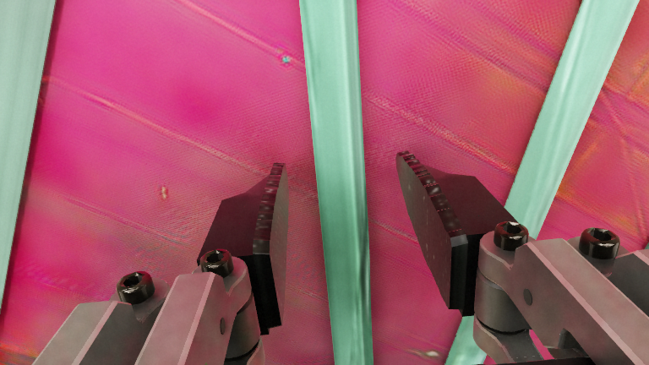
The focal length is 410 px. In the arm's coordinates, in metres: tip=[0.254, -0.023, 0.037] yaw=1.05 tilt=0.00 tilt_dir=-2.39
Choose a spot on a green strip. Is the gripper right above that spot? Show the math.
Green strip: at (336, 57)
Spot straight below the gripper: (339, 166)
Error right in the image: about 0.002 m
Error up in the image: about 0.036 m
Image right, in the arm's axes = (cos(yaw), sin(yaw)) = (cos(1.05), sin(1.05)) = (0.498, 0.867)
Image up, in the arm's axes = (-sin(yaw), cos(yaw)) = (-0.867, 0.498)
Move = error right * image right + error up * image up = 0.002 * (0.498, 0.867) + 0.036 * (-0.867, 0.498) = (-0.030, 0.020) m
Goal = tip + move = (0.254, -0.023) + (-0.030, 0.020) = (0.224, -0.003) m
Distance to move = sqrt((-0.030)^2 + 0.020^2) = 0.036 m
Lined up (within 0.02 m)? 0.036 >= 0.02, so no
